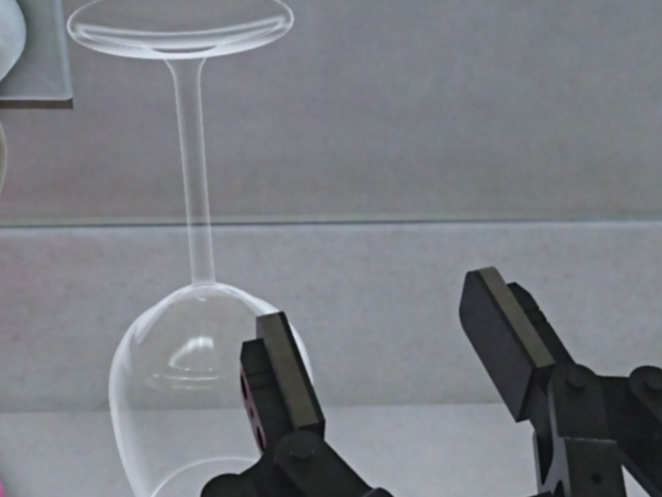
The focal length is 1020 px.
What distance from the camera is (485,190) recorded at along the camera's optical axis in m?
0.47

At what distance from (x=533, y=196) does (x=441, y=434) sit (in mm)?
124

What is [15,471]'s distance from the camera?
1.557 ft

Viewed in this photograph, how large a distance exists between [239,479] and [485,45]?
270mm

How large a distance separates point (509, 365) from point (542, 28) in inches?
8.60

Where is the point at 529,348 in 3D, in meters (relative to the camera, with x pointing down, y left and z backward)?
(0.025, -0.049, -0.249)

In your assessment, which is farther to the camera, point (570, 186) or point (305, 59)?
point (570, 186)

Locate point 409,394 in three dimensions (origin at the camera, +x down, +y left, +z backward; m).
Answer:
(0.074, -0.040, -0.511)

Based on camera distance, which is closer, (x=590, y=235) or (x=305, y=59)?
(x=305, y=59)

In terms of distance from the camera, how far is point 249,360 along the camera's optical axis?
24.7 cm

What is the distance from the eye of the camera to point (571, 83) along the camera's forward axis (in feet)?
1.45

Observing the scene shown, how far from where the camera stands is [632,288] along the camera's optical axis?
483mm

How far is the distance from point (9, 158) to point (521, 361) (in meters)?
0.29

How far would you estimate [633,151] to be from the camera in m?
0.46

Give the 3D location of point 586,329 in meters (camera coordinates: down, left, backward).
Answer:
(0.040, -0.125, -0.494)

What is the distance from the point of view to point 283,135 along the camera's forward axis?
45.3 cm

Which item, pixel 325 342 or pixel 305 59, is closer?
pixel 305 59

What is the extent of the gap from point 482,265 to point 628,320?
81 millimetres

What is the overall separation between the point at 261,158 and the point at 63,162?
0.287 feet

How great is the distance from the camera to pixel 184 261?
472 millimetres

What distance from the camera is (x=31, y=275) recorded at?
474 millimetres
